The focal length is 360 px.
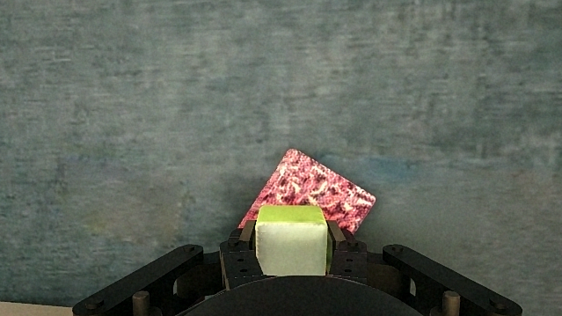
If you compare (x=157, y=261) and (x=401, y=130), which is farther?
(x=401, y=130)

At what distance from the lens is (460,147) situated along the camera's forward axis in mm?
212

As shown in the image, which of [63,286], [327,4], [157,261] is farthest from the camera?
[63,286]

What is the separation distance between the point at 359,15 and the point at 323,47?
0.027m

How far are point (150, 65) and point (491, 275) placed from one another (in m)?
0.244

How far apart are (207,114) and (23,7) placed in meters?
0.120

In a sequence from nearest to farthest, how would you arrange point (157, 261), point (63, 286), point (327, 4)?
point (157, 261) < point (327, 4) < point (63, 286)

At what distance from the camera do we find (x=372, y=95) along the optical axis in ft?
0.689

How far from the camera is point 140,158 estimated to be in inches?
8.52

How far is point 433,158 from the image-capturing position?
0.700ft

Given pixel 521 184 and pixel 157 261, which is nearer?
pixel 157 261

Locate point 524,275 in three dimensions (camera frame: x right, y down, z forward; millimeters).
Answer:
(153, 73, 220)

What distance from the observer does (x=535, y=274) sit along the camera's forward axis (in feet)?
0.722

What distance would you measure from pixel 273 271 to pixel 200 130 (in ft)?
0.304

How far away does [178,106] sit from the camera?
0.698 feet

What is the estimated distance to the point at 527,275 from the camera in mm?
220

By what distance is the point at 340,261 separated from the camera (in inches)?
4.91

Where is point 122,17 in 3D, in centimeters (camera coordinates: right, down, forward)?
(-9.1, -8.0, 20.8)

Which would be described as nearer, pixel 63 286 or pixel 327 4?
pixel 327 4

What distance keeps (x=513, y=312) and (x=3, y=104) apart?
10.57 inches

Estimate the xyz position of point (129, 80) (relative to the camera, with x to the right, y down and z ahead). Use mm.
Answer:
(-89, -45, 212)

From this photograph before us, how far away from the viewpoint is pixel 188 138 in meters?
0.215

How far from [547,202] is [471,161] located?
54mm
